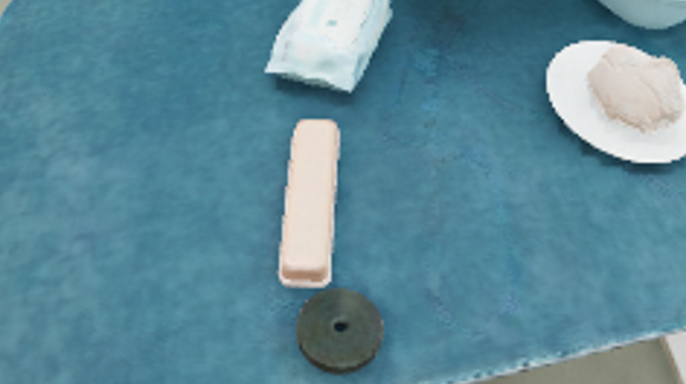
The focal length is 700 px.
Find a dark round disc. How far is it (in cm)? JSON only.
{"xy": [335, 347], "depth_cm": 63.0}
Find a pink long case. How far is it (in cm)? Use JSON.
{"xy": [312, 196], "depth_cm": 70.3}
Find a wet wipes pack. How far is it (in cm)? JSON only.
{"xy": [332, 42], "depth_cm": 76.4}
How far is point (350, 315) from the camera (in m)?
0.647
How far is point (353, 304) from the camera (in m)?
0.653
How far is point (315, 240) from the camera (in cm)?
67.6
